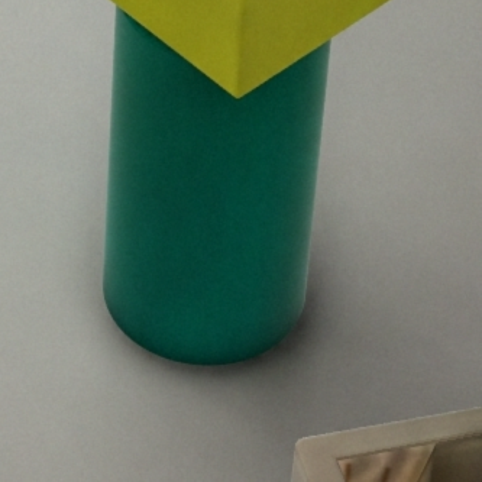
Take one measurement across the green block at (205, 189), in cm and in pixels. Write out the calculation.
Real size ≈ 2.8 cm
Endpoints: (107, 180), (315, 201)
Apparent size = √((315 - 107)² + (201 - 180)²) = 209 px
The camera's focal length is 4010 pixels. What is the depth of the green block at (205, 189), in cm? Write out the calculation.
Depth = focal length · real size / apparent size = 4010 · 2.8 / 209 = 53.7 cm
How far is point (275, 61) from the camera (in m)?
0.511
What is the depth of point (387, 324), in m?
0.562
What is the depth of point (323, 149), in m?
0.586
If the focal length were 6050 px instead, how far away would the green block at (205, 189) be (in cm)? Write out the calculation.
Depth = focal length · real size / apparent size = 6050 · 2.8 / 209 = 81.1 cm
